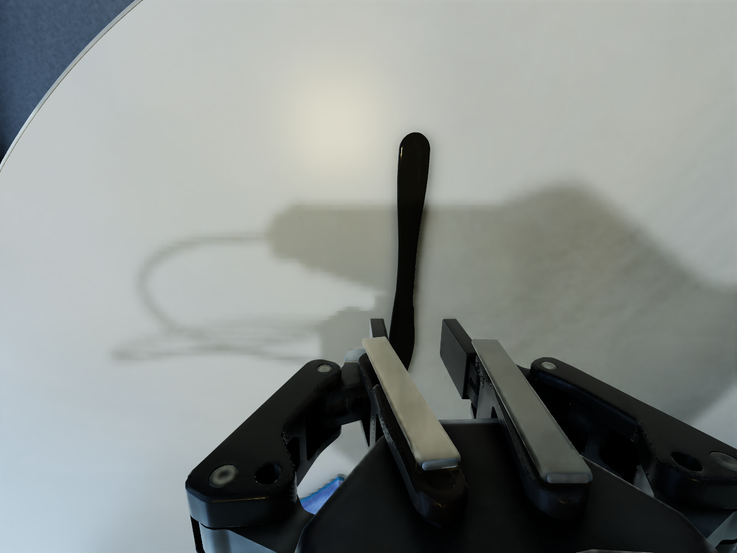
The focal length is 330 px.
Input: If you stretched a string from the spot at <694, 103> straight to the spot at <447, 218>, how long would it be?
A: 23 in
B: 12 in
C: 3 in
D: 6 in
Output: D
Input: For the log: distance between the spot at <105, 316> and the spot at <149, 185>?
A: 2 in
B: 4 in
Output: B
Input: depth check: the spot at <282, 456> vs the spot at <694, 103>, which is farther
A: the spot at <282, 456>
B: the spot at <694, 103>
Output: B
